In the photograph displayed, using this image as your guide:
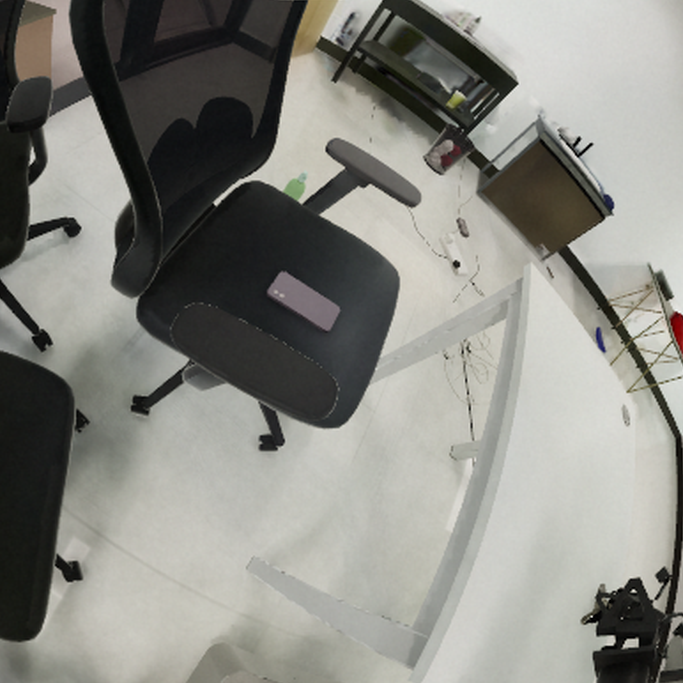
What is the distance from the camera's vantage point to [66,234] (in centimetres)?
91.2

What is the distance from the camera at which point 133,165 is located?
13.47 inches

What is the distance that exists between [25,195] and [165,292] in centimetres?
39.8

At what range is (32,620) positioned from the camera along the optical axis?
11.41 inches

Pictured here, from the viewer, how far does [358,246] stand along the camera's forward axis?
34.60 inches

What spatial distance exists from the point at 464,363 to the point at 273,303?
1.16m

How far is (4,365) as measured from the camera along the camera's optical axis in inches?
16.18

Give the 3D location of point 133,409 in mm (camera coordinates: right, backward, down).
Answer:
(-539, -842, 181)

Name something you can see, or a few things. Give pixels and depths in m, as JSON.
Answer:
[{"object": "phone", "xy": [317, 308], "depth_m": 0.736}]

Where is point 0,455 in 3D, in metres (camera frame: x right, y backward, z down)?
(-0.503, -0.361, 0.175)

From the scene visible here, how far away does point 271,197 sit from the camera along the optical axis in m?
0.83

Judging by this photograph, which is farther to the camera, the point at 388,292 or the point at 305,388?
the point at 388,292

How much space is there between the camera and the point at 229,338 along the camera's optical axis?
1.577ft

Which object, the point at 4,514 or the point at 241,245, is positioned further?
the point at 241,245

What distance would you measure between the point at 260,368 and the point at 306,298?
11.27 inches

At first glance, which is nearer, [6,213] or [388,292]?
[6,213]

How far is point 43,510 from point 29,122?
62.2 cm

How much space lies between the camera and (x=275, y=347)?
503mm
